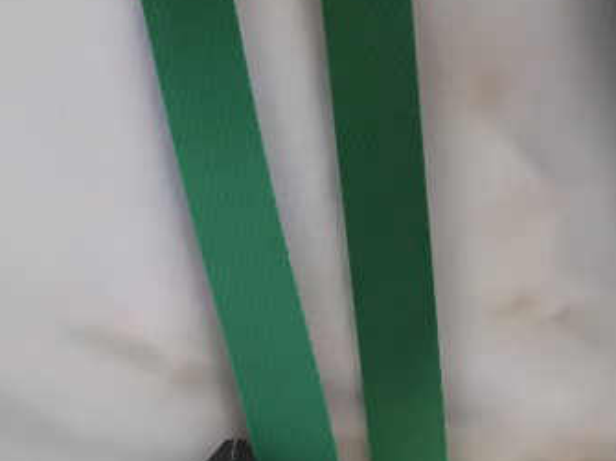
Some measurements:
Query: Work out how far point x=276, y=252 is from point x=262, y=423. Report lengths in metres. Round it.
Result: 0.04 m.
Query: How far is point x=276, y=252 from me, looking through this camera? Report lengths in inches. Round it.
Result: 7 in.
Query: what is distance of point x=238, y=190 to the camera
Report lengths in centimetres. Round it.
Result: 18 cm.
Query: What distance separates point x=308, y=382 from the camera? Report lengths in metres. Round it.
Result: 0.19 m.
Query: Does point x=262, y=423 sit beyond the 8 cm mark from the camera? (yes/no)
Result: Yes.
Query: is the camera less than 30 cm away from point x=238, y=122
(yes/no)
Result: Yes.
